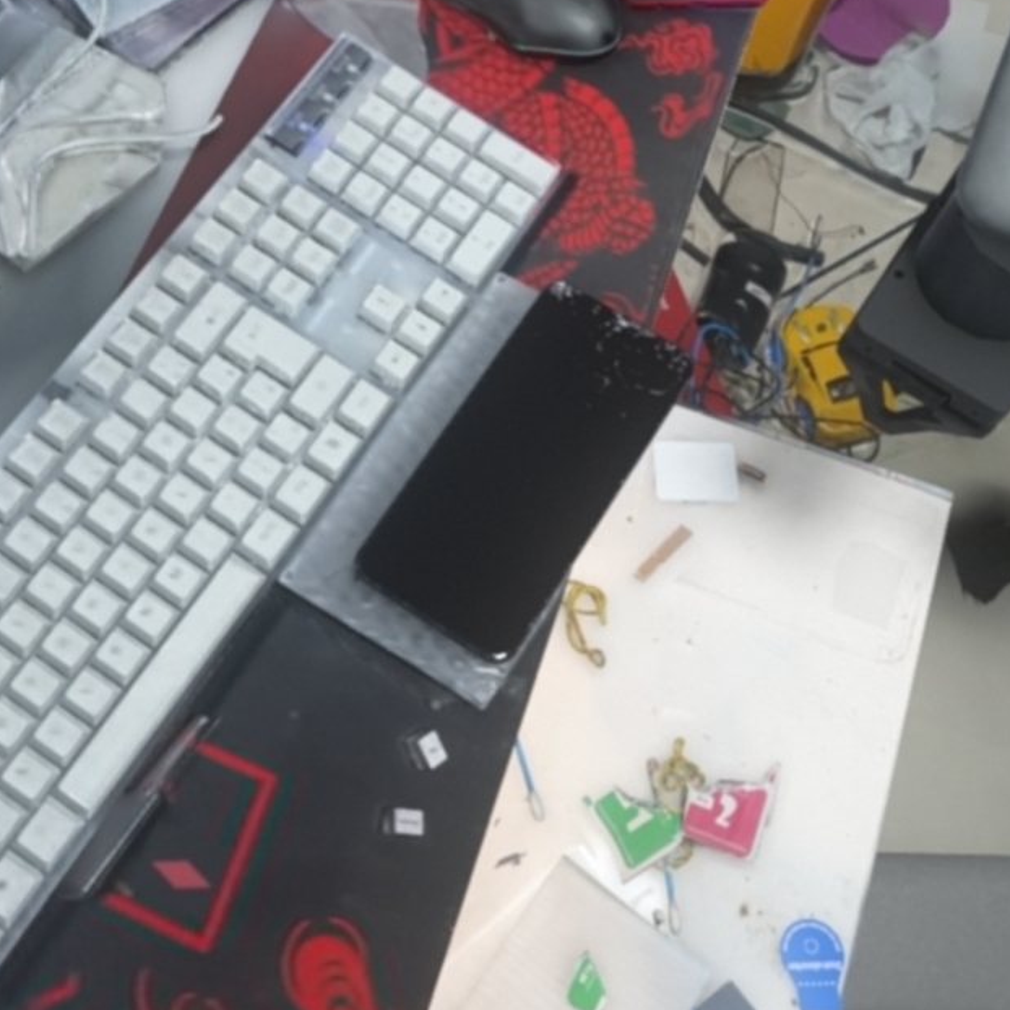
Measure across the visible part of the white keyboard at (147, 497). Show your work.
True size ≈ 13.1 cm
Edge pixels: (29, 402), (265, 592)
Size in the image = √((265 − 29)² + (592 − 402)²) = 303 px
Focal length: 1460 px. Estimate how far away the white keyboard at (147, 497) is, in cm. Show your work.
Distance from the camera = focal length × true size / size in the image = 1460 × 13.1 / 303 = 63.1 cm
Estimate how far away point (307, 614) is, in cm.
59.9
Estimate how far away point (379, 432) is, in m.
0.628
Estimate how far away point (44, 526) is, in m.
0.604
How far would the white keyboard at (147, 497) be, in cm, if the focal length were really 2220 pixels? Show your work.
Distance from the camera = focal length × true size / size in the image = 2220 × 13.1 / 303 = 96.0 cm
